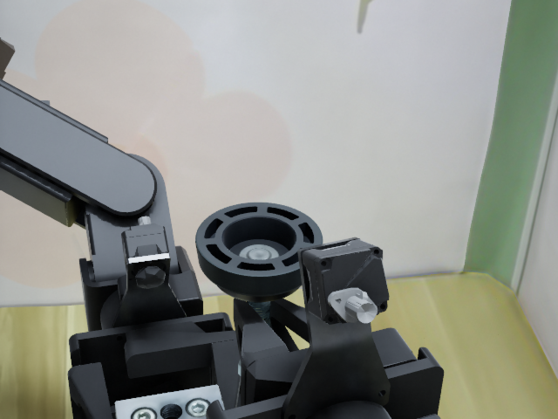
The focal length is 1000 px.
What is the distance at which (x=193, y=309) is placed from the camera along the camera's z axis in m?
0.660

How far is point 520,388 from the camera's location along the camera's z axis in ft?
3.275

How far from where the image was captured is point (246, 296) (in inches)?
17.99

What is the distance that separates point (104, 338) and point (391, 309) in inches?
20.33

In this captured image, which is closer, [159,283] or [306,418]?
[306,418]

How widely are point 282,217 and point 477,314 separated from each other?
2.123ft

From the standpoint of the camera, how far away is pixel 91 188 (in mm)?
685

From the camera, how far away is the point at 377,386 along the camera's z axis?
0.409 meters

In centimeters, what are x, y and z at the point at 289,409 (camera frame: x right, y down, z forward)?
(0.4, 7.9, 39.7)

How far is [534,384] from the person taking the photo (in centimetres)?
100.3

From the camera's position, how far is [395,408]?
427 mm

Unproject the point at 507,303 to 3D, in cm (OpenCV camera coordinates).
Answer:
(25.1, 10.3, 109.6)

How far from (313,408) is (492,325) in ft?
2.299

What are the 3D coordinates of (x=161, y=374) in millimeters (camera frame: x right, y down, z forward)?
(-76, 107, 652)

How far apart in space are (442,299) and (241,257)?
26.72 inches

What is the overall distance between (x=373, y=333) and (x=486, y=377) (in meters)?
0.608

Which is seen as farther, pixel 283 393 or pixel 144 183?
pixel 144 183

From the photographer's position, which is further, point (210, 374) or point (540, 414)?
point (540, 414)

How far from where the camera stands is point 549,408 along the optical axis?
97.9cm

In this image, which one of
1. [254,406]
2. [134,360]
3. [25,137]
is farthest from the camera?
[25,137]

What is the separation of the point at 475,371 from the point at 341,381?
0.646 m

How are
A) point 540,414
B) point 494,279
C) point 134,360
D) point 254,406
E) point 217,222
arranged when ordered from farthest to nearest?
point 494,279 → point 540,414 → point 134,360 → point 217,222 → point 254,406

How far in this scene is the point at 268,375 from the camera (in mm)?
415
